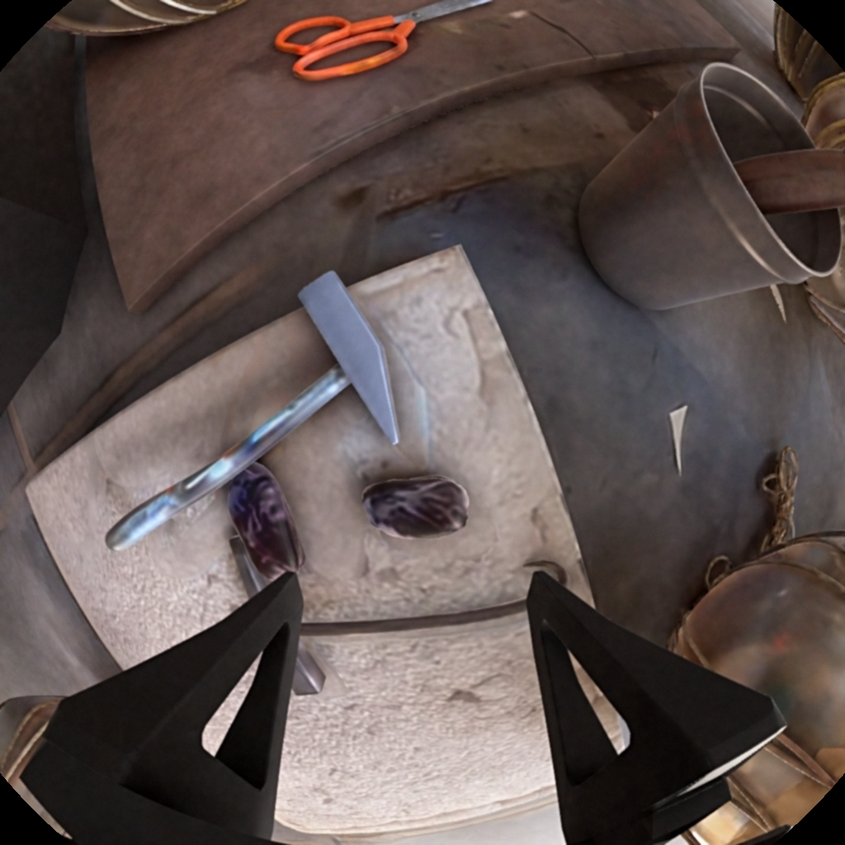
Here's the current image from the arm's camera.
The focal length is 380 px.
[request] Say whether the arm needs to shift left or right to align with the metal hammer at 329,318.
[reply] left
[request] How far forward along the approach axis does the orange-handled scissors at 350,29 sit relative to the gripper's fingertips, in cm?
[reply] 21.6
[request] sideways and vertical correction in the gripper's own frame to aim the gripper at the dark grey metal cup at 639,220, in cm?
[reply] 12.7 right and 12.6 up
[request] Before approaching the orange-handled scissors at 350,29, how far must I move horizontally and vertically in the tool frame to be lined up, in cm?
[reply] 5.3 left and 31.1 up
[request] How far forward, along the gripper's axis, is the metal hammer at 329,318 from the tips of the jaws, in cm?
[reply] 9.7
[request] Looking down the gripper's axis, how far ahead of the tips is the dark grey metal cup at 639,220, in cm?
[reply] 12.1
